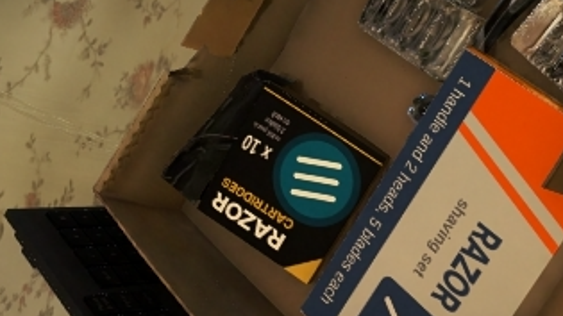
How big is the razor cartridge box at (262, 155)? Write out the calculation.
True span: about 11.3 cm
Edge pixels: (209, 119), (352, 217)
Apparent span = sqrt((352 - 209)^2 + (217 - 119)^2) = 173 px
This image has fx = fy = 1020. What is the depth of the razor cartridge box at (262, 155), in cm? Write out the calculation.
Depth = focal length * true span / apparent span = 1020 * 11.3 / 173 = 66.6 cm
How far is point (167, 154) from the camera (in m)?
0.687
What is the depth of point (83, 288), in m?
0.613
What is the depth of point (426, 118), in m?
0.592
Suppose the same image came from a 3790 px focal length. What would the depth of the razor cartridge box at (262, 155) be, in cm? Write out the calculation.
Depth = focal length * true span / apparent span = 3790 * 11.3 / 173 = 247.6 cm
